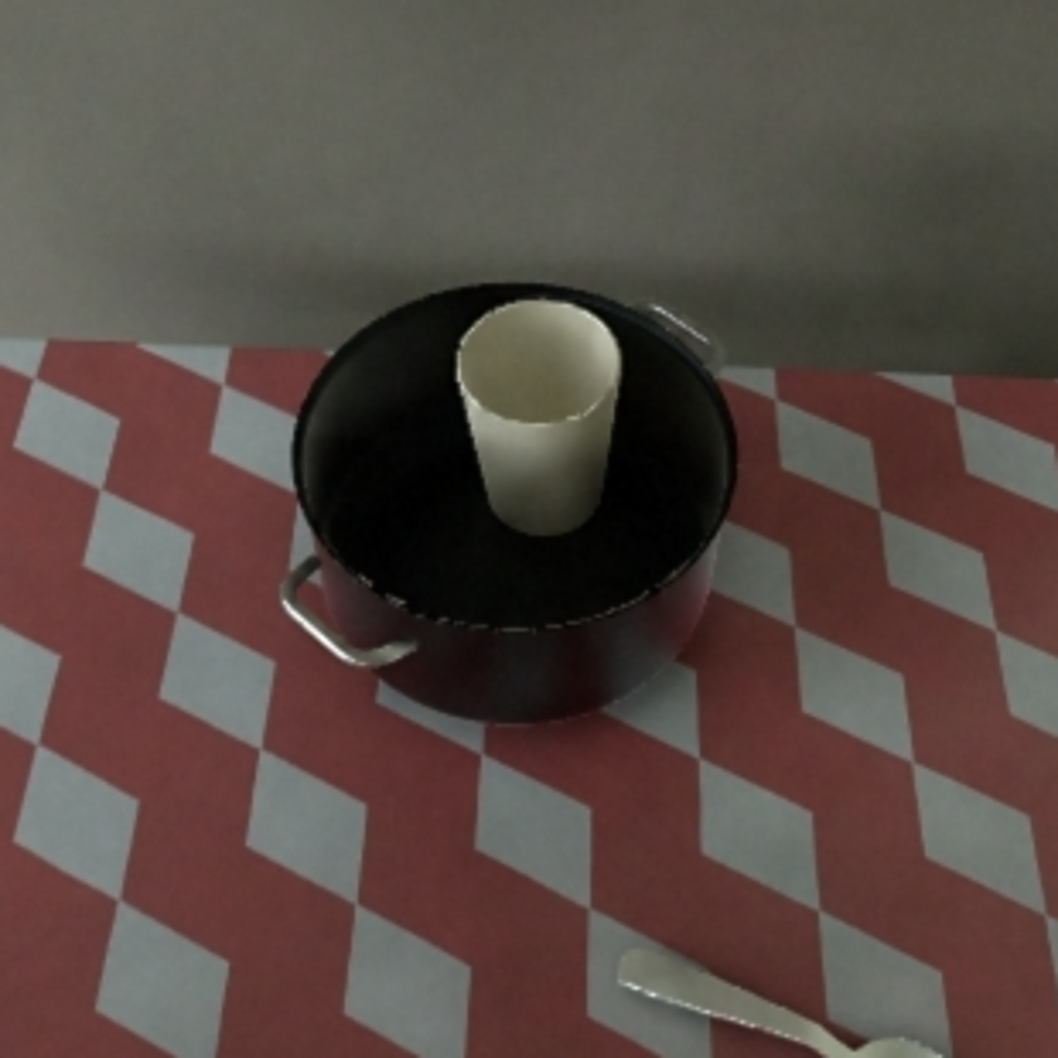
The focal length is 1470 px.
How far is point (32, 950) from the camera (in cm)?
54.4
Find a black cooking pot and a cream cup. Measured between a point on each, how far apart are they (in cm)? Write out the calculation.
Black cooking pot: pixel (383, 479), depth ~ 67.1 cm
Cream cup: pixel (571, 377), depth ~ 64.2 cm
Difference across the image ~ 9.6 cm
Depth difference = 67.1 - 64.2 = 2.9 cm
Total distance = sqrt(difference across the image**2 + depth difference**2) = sqrt(9.6**2 + 2.9**2) = 10.0 cm
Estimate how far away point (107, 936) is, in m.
0.55
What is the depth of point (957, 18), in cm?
65.9
